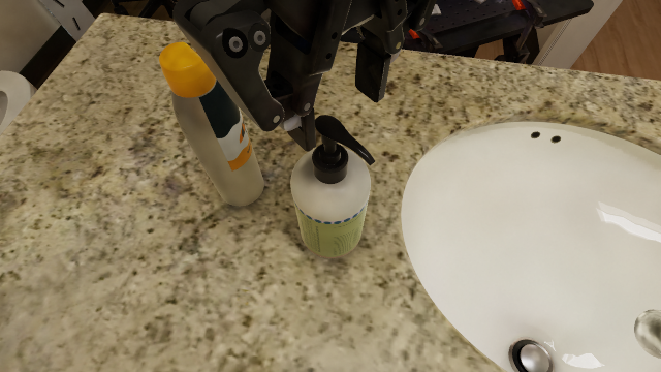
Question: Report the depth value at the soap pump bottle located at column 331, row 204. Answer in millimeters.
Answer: 260

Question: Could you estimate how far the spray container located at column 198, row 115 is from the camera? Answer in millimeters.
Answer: 261

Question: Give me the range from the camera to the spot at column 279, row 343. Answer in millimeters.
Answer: 324

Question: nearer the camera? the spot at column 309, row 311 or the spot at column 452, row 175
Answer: spot at column 309, row 311

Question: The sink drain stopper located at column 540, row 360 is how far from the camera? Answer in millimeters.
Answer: 444

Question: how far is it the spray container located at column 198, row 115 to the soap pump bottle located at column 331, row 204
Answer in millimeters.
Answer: 121

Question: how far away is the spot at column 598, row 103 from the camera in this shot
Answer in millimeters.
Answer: 469

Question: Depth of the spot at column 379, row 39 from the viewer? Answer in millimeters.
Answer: 193

